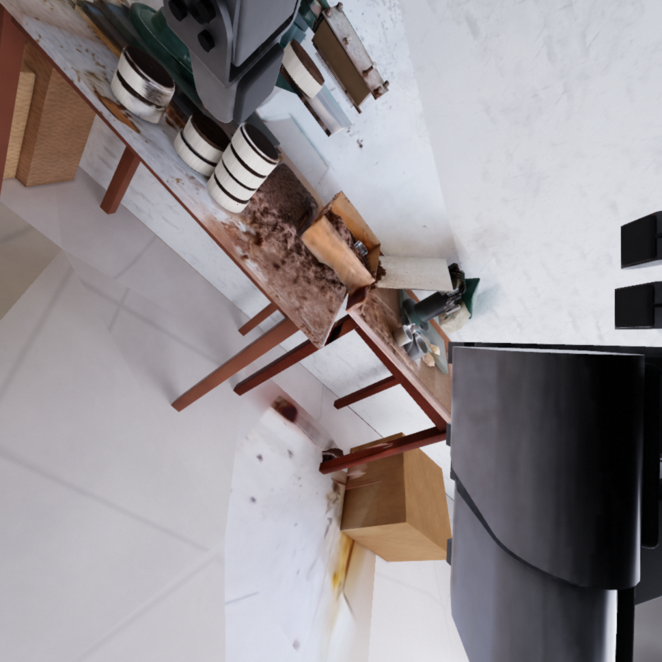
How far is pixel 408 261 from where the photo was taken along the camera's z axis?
1.226 metres

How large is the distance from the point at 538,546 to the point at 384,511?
1.578 m

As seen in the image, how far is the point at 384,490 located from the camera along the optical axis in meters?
1.432

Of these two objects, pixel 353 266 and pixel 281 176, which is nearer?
pixel 353 266

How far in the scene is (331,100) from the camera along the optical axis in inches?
33.61

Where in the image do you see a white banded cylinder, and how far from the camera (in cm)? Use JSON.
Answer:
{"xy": [128, 96], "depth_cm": 56.3}

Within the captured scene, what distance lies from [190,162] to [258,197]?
168 mm

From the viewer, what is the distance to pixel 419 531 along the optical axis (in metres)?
1.289

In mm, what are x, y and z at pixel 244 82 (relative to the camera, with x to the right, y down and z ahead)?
(-28, -79, 93)

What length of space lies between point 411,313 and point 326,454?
0.922 meters

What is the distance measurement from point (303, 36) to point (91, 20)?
0.469 meters

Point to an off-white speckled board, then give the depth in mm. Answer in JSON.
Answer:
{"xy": [397, 270], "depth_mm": 1163}

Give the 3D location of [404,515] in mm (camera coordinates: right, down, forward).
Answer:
(322, 822, 1275)

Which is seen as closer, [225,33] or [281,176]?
[225,33]

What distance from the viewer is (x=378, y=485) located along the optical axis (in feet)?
4.835

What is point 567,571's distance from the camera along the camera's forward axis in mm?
29

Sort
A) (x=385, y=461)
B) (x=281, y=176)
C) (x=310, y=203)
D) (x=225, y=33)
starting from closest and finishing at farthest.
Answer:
(x=225, y=33)
(x=281, y=176)
(x=310, y=203)
(x=385, y=461)

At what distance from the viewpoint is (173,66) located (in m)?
0.684

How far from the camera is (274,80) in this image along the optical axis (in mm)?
109
